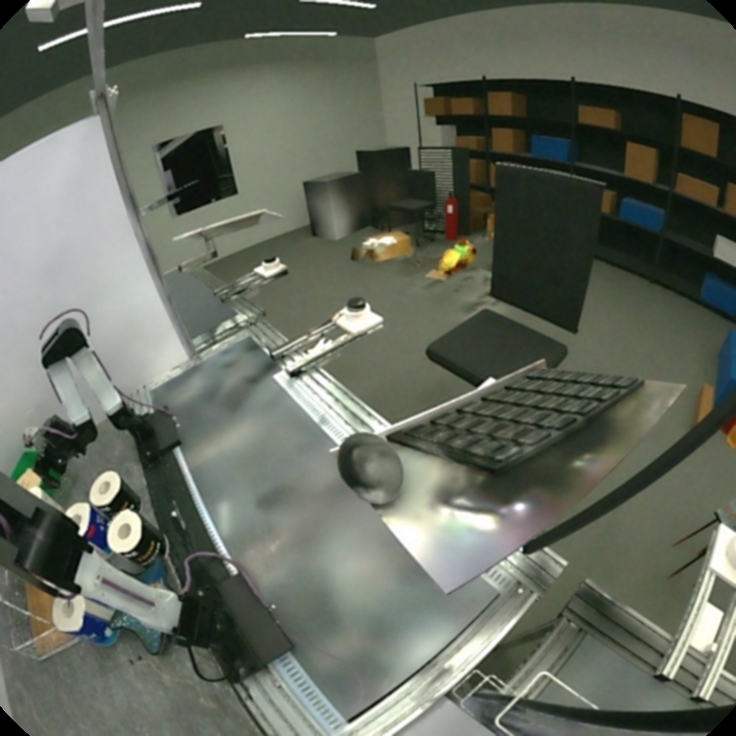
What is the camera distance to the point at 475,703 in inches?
10.75

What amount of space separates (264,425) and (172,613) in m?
0.553

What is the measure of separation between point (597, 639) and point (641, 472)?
0.539 metres

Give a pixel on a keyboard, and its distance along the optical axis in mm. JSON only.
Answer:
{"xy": [516, 413], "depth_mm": 322}

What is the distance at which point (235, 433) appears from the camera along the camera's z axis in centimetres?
84.7

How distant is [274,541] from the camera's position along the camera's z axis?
611mm

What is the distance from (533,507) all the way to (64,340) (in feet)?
2.879

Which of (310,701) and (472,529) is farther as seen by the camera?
(310,701)

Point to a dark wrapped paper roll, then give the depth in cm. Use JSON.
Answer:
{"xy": [143, 542], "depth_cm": 52.2}

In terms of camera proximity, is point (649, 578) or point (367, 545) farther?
point (649, 578)

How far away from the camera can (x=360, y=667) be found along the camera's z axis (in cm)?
41.3

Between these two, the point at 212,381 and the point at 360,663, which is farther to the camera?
the point at 212,381

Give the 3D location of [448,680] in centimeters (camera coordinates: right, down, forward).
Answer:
(13.1, 50.6, 38.4)

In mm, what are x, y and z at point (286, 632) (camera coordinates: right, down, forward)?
(-143, 462, 468)

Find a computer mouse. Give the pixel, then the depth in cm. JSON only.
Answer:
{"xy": [369, 460], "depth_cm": 30.0}

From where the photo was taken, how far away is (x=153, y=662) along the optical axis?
395 millimetres

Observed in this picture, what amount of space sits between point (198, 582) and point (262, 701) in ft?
0.900

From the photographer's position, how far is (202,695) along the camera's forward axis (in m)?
0.360

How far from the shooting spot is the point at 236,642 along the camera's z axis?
42.9 centimetres

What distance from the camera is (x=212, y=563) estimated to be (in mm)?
576
